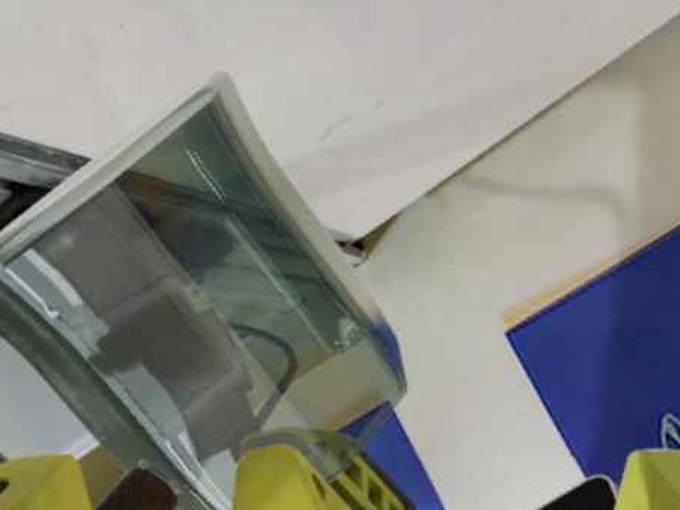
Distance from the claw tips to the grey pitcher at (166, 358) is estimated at 12.5 cm.
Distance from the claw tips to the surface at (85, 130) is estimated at 39.2 cm.
